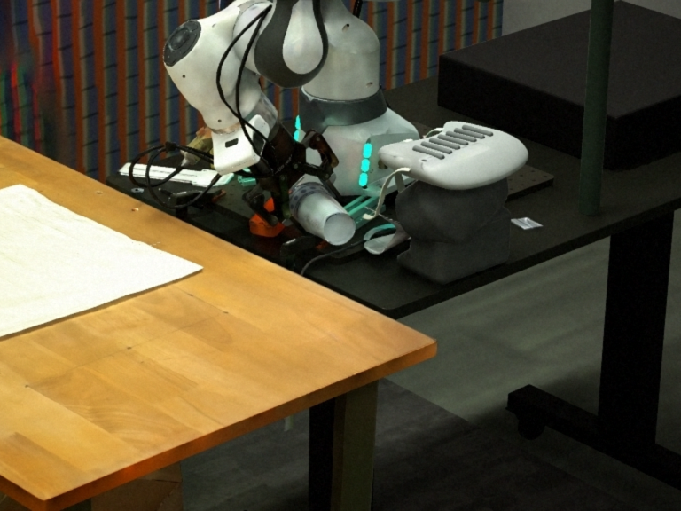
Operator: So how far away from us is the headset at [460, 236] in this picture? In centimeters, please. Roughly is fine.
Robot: Close to 323 cm.
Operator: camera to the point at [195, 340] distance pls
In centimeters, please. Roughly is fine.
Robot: About 291 cm.
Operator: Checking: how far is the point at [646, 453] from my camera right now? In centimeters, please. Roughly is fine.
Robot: Close to 420 cm.
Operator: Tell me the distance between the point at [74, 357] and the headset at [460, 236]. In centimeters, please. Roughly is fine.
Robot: Estimated: 62 cm.
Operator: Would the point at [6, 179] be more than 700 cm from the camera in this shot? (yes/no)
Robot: No.
